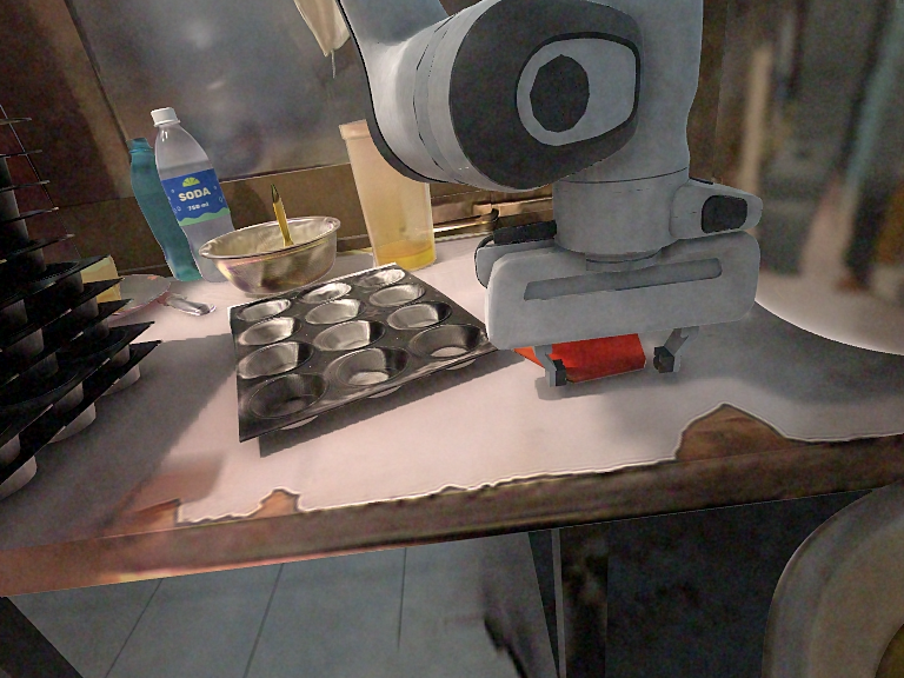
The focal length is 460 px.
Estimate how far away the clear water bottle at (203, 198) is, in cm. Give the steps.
Real span ≈ 8.5 cm
Edge pixels: (173, 211), (222, 191)
Span in pixels = √((222 - 173)² + (211 - 191)²) = 53 px
Distance from the camera = focal length · real span / span in pixels = 460 · 8.5 / 53 = 73.8 cm
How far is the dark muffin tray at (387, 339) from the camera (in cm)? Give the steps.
Real span ≈ 25.1 cm
Edge pixels: (236, 374), (465, 309)
Span in pixels = √((465 - 236)² + (374 - 309)²) = 238 px
Distance from the camera = focal length · real span / span in pixels = 460 · 25.1 / 238 = 48.5 cm
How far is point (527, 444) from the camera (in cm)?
34.7
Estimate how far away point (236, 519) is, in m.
0.322
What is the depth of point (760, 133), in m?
0.325
